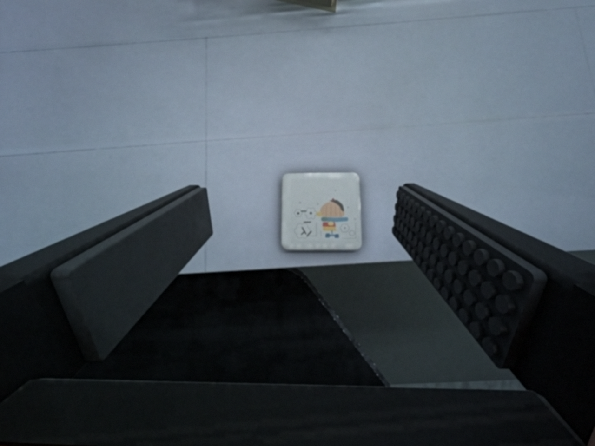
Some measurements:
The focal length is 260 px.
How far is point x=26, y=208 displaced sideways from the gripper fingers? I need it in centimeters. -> Left: 21.4 centimeters
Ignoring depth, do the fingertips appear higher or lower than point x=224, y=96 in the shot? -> Lower
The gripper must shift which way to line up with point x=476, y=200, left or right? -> Right
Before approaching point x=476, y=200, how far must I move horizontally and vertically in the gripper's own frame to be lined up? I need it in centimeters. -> Right: 12.6 centimeters, then down: 1.9 centimeters
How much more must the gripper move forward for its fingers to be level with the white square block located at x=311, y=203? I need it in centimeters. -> 6.7 centimeters
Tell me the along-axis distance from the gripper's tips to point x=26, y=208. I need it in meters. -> 0.071 meters
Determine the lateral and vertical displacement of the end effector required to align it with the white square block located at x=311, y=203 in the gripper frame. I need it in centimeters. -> Right: 0.6 centimeters, then down: 2.0 centimeters
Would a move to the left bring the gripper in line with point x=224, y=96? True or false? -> True
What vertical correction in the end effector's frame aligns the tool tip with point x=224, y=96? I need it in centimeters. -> Up: 5.4 centimeters
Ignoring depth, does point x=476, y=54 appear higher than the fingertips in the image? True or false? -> True
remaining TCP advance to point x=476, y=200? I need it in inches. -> 2.9 inches
